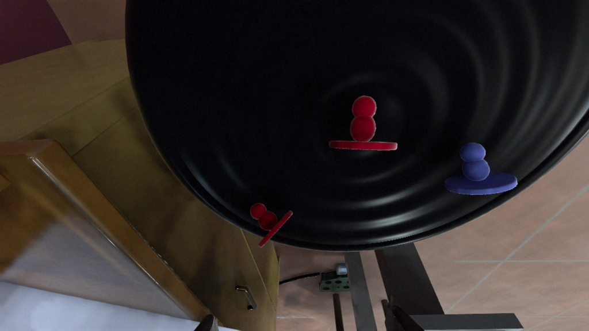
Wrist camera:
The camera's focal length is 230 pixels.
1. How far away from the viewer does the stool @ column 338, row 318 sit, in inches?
39.7 in
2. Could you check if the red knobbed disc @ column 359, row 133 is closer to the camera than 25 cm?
yes
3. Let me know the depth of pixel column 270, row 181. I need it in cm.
20.4 cm
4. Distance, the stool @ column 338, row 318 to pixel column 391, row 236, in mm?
978 mm
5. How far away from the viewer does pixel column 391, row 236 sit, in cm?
24.4 cm
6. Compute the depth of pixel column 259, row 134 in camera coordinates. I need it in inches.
6.8 in
